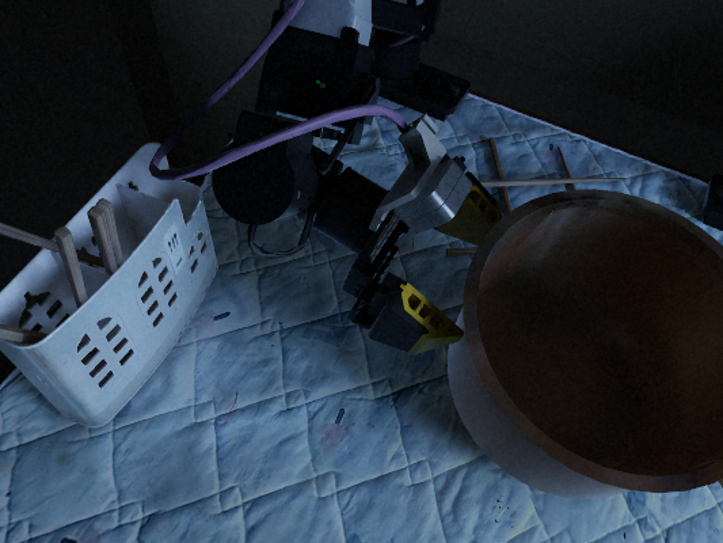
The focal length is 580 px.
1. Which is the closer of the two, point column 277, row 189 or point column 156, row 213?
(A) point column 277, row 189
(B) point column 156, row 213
(A) point column 277, row 189
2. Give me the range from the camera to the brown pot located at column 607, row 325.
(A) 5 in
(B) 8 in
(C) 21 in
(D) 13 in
(C) 21 in
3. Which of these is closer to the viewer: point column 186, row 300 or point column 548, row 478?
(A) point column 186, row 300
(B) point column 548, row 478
(B) point column 548, row 478
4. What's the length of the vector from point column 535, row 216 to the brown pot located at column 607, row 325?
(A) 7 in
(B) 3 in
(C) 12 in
(A) 7 in
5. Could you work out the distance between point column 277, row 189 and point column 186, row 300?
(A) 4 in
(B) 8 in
(B) 8 in
